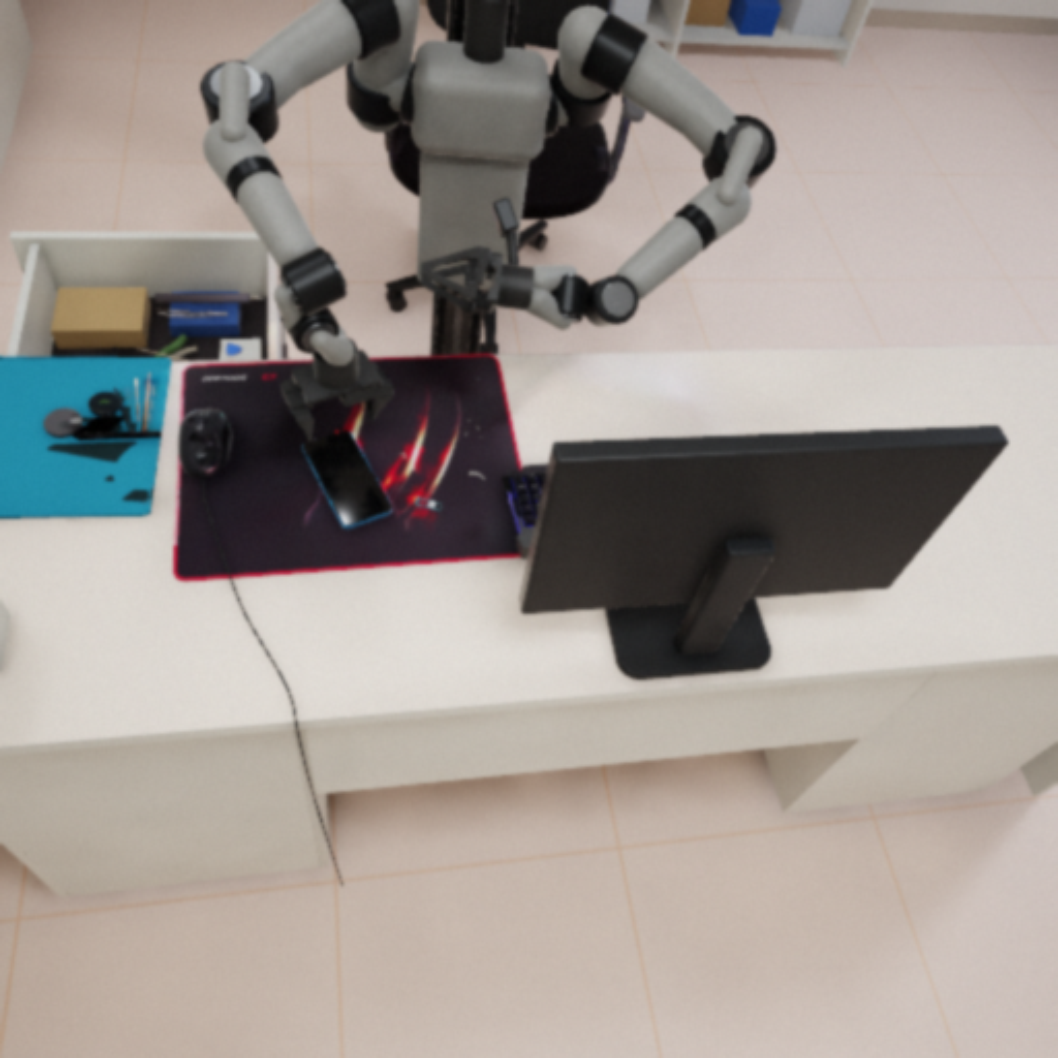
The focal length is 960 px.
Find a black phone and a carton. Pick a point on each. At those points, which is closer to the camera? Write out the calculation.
Black phone: at (331, 465), depth ≈ 139.7 cm
Carton: at (106, 313), depth ≈ 168.7 cm
Comparison: 139.7 < 168.7
Closer: black phone
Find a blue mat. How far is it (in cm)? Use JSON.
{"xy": [32, 476], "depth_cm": 133.7}
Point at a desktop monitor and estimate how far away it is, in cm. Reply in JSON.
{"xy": [740, 509], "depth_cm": 105.5}
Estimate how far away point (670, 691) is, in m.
1.283
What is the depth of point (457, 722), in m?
1.318
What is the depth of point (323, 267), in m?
1.092
